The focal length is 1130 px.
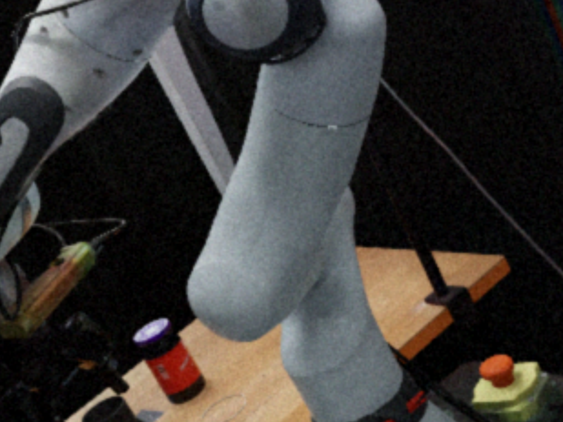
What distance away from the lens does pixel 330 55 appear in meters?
0.990

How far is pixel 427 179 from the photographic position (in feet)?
6.648

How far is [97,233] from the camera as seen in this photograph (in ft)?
7.673

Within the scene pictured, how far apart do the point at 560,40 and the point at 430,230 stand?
17.11 inches

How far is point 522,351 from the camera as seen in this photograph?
6.971ft

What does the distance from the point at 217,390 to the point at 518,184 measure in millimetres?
607

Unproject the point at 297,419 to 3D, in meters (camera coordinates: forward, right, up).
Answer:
(1.627, 0.024, -0.301)

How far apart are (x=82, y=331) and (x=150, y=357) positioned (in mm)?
556

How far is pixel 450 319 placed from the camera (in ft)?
5.686

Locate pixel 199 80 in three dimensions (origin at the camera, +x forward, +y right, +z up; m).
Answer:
(2.405, -0.174, 0.276)

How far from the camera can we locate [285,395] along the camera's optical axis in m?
1.712

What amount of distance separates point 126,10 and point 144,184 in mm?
1449

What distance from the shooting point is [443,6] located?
1.810 metres

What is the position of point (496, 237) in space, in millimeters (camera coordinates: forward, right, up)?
(2013, 377, -47)

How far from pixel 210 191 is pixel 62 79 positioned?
4.796ft

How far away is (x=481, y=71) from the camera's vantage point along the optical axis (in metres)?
1.837

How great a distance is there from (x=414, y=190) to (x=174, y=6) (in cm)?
113.3

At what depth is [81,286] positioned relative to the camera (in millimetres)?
2325
